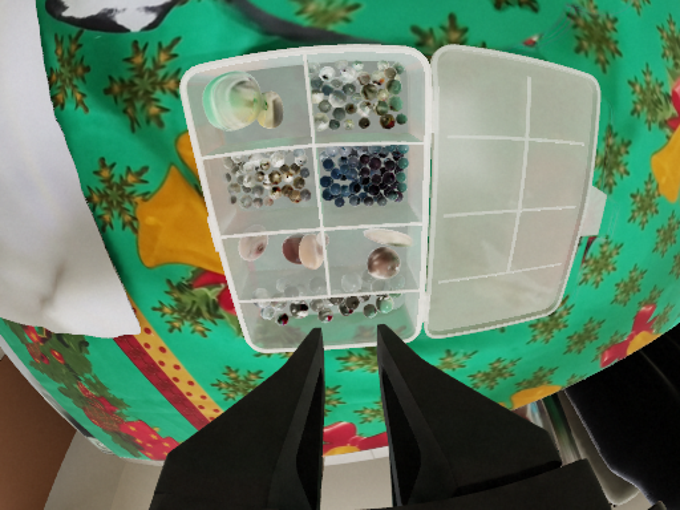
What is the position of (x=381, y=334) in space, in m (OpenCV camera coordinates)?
(0.013, 0.025, 0.099)

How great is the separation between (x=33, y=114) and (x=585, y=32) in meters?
0.302

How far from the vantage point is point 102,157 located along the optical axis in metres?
0.128

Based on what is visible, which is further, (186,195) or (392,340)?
(186,195)

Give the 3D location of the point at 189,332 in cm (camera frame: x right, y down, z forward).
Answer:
(-9.8, 5.0, 18.8)

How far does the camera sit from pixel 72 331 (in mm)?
182

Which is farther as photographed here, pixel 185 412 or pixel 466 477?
pixel 185 412

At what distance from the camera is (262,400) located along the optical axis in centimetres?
6.0

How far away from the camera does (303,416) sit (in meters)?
0.065

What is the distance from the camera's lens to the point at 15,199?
12.7 cm

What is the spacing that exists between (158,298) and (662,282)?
0.419 m

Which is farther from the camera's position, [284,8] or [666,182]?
[666,182]

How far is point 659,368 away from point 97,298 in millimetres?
784

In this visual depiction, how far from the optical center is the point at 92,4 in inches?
3.48

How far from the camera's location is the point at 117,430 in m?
0.265

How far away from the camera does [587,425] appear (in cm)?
38.2

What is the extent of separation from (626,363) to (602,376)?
0.059 metres
